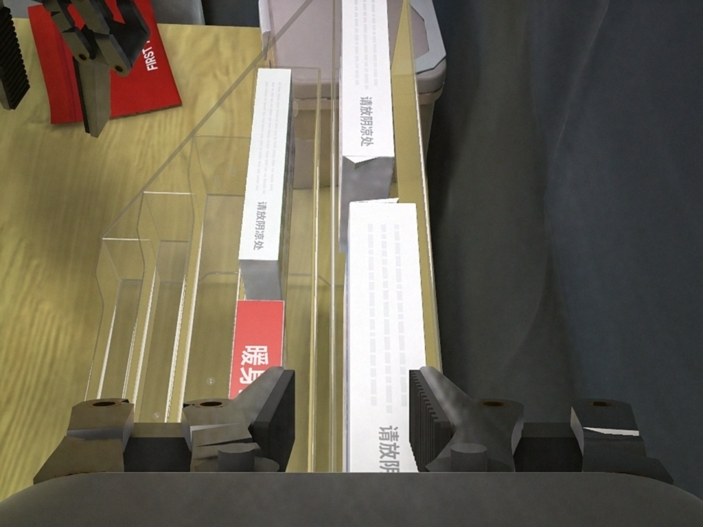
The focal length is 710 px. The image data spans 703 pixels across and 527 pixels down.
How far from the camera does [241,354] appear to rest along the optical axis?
12.60 inches

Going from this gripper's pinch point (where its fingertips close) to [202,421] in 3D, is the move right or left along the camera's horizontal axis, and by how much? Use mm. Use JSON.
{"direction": "left", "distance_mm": 24}

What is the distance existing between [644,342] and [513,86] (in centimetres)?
33.8

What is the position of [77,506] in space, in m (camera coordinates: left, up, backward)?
(0.025, -0.022, -0.063)

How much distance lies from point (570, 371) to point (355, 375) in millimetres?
121

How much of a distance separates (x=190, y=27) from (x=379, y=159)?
61.4 centimetres

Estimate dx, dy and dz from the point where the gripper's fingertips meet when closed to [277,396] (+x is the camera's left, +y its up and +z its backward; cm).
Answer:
(1.7, 1.0, 3.8)

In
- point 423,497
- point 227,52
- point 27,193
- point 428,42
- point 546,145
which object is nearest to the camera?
point 423,497

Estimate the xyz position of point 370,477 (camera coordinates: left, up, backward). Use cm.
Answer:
(-0.2, -2.2, -7.2)

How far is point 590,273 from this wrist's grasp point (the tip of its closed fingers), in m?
0.097

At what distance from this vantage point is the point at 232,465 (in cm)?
8.4

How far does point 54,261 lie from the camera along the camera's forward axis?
64.9 cm

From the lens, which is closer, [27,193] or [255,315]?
[255,315]

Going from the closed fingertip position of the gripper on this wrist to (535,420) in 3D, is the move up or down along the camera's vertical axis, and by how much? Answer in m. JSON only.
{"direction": "down", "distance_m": 0.054}

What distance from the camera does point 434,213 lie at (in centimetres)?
85.7

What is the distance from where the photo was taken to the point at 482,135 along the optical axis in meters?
0.613

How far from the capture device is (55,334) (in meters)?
0.610

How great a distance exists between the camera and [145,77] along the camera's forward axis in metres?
0.768

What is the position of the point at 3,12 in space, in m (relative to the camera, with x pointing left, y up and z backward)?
(0.189, 0.136, -0.383)

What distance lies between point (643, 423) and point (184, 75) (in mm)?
689

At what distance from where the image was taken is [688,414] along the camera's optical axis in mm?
176

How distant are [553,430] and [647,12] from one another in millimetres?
117

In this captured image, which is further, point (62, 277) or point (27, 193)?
point (27, 193)

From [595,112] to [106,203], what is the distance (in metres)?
0.560

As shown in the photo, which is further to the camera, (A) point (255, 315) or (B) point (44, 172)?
(B) point (44, 172)

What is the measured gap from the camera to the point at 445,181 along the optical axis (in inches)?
31.04

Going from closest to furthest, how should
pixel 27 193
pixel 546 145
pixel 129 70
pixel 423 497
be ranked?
pixel 423 497 → pixel 546 145 → pixel 129 70 → pixel 27 193
